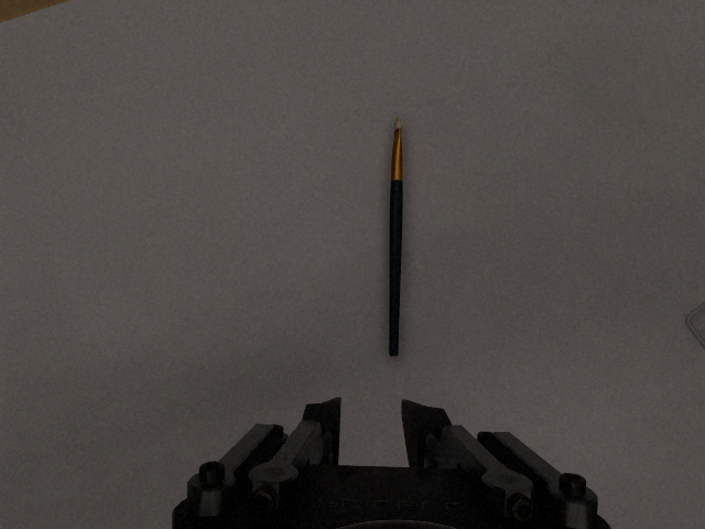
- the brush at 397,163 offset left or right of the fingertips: 1.9 cm right.
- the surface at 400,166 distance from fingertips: 15.9 cm.
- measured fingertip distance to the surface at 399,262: 10.9 cm.
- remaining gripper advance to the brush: 10.4 cm.
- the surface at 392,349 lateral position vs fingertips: 1.5 cm right.
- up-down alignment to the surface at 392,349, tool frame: 0.9 cm up.
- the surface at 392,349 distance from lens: 30.5 cm.
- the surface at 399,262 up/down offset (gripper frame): 5.9 cm up.
